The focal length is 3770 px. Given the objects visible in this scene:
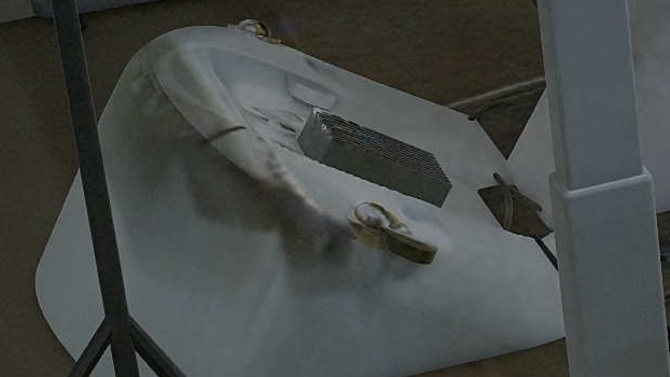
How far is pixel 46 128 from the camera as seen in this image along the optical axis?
4306 millimetres

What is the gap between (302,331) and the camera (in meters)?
3.65

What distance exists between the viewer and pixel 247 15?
14.825 feet

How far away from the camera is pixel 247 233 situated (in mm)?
3648

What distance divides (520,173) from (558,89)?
0.92 meters

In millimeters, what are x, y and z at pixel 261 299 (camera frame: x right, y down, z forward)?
(-71, 108, 3646)

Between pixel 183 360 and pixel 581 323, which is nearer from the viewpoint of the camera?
pixel 581 323

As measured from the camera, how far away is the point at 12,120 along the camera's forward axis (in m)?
4.34

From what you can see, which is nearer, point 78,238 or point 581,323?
point 581,323

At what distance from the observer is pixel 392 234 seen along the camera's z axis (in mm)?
3639

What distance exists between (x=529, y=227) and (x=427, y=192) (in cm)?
15.2

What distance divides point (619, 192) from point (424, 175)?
2.285 feet

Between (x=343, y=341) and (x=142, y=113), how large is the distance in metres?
0.33

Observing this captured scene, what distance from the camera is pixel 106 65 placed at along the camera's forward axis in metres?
4.44

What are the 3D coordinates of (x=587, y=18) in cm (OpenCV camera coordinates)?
(20.7, -13.9, 308.7)

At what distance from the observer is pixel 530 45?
4.34m

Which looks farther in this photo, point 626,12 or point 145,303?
point 145,303

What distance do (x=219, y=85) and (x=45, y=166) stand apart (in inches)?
17.08

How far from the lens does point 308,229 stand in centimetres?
363.1

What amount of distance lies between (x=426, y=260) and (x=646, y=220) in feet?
1.66

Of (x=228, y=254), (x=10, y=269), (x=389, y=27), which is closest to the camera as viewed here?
(x=228, y=254)

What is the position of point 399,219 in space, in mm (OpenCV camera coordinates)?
(63, 30, 3693)

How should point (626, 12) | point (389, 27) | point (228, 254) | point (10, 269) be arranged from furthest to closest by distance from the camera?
point (389, 27) → point (10, 269) → point (228, 254) → point (626, 12)
